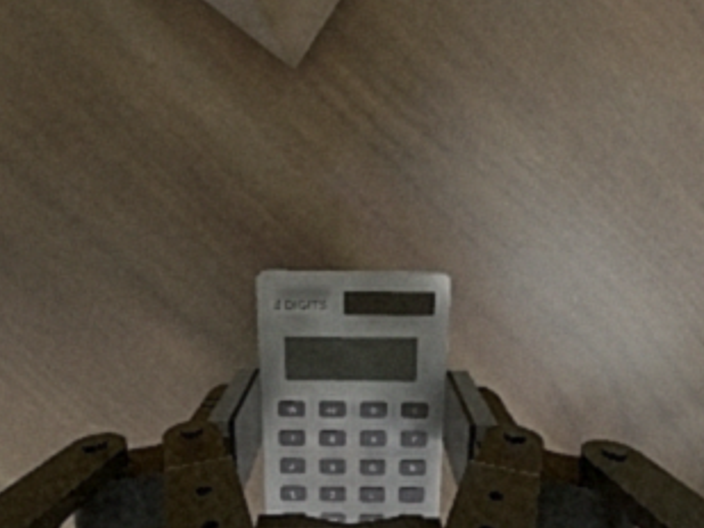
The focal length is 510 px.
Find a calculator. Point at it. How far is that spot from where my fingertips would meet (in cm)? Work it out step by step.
Where the fingertips would meet: pixel (353, 406), depth ≈ 15.2 cm
Calculator: pixel (320, 410), depth ≈ 15.0 cm
Forward = object depth − fingertip depth = 15.0 − 15.2 = -0.2 cm
Right of the fingertips ≈ -1.0 cm
Down from the fingertips ≈ 0.2 cm
Total distance = √(forward² + right² + down²) = √((-0.2)² + (-1.0)² + 0.2²) = 1.0 cm
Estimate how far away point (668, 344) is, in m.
0.191
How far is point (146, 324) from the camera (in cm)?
19.5
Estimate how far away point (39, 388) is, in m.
0.202
